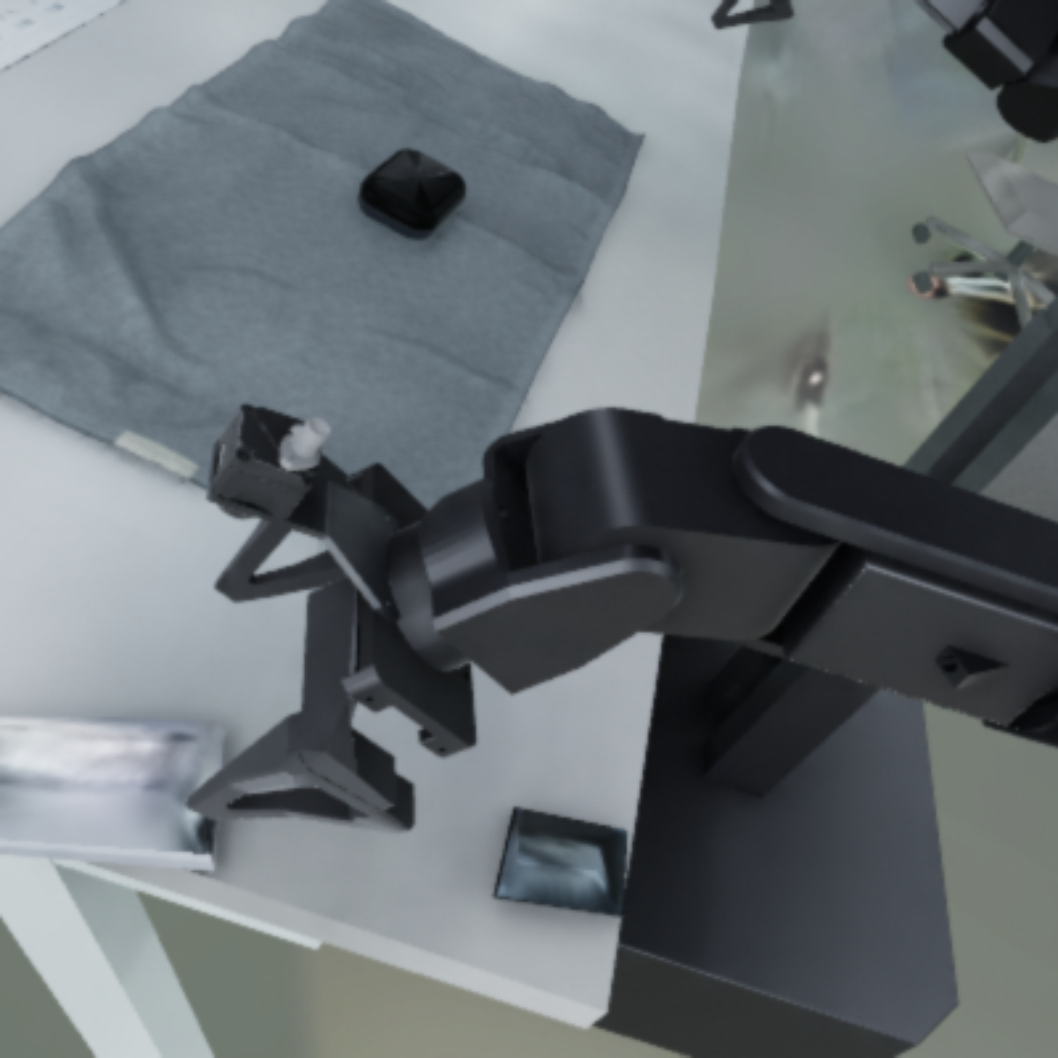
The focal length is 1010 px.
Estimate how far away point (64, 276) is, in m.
0.609
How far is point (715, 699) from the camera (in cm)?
127.1
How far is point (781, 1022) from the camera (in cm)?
110.0
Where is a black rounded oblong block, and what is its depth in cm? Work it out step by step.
Position in the image: (416, 199)
Endpoints: (372, 172), (452, 215)
Apparent span = √((452 - 372)² + (215 - 172)²) = 91 px
Actual span ≈ 6.8 cm
Depth = focal length × actual span / apparent span = 1010 × 6.8 / 91 = 75.5 cm
